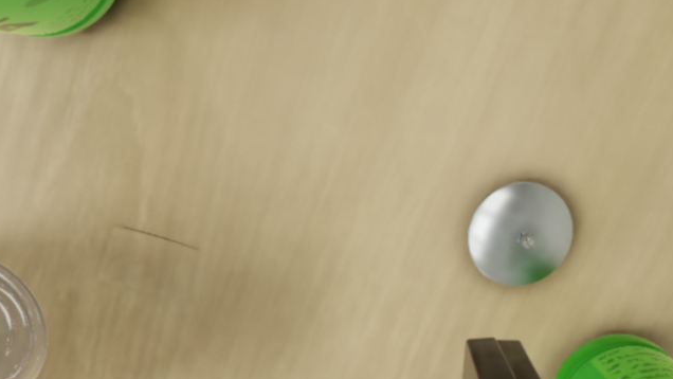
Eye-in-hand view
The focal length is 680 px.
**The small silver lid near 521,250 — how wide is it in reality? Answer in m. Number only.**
0.050

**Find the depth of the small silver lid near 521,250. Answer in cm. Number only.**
31.9

